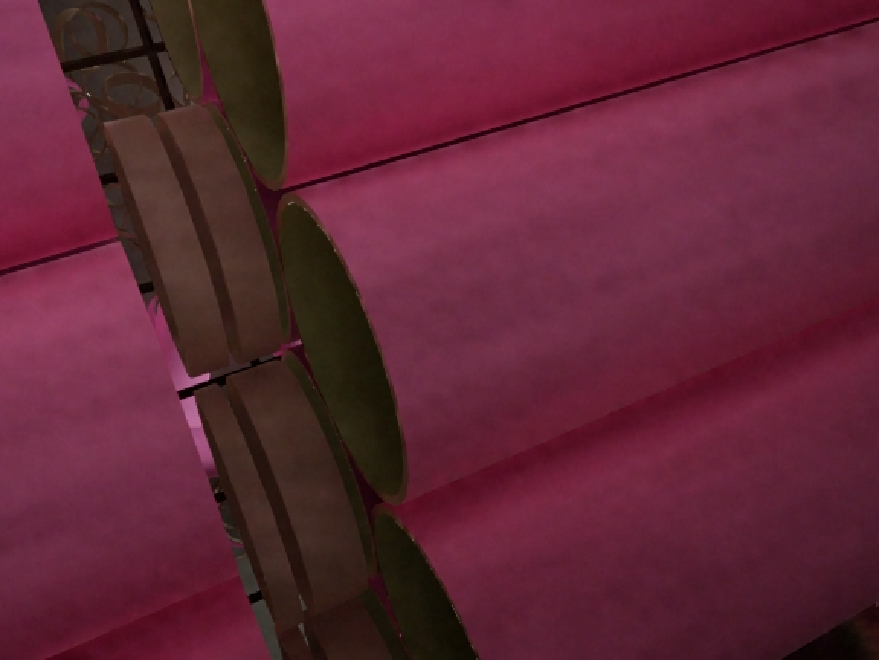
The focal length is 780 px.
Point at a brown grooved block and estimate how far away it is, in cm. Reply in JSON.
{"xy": [202, 341], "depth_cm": 14.6}
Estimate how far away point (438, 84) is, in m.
0.115
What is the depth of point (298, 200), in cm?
11.7
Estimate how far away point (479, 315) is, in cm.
10.6
